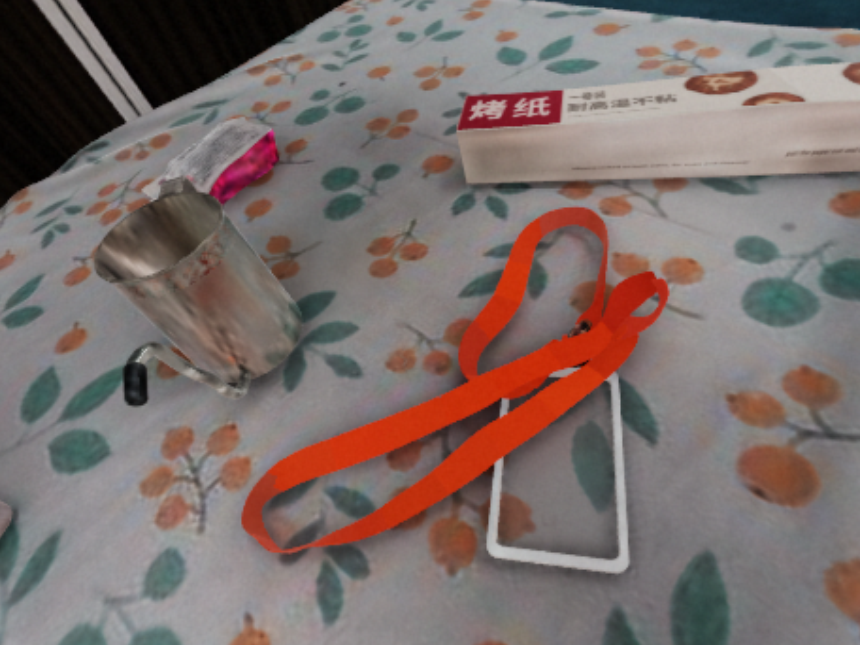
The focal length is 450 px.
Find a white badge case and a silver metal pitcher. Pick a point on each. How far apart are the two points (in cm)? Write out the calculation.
White badge case: pixel (566, 508), depth: about 19.5 cm
Silver metal pitcher: pixel (193, 272), depth: about 21.1 cm
Difference across the image: about 20.0 cm
Depth difference = 21.1 - 19.5 = 1.6 cm
Distance = sqrt(difference across the image^2 + depth difference^2) = sqrt(20.0^2 + 1.6^2) = 20.1 cm
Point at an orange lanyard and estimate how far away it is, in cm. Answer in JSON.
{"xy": [604, 361], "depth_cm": 22.3}
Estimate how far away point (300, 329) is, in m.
0.282
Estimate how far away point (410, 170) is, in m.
0.365
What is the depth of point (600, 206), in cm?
30.2
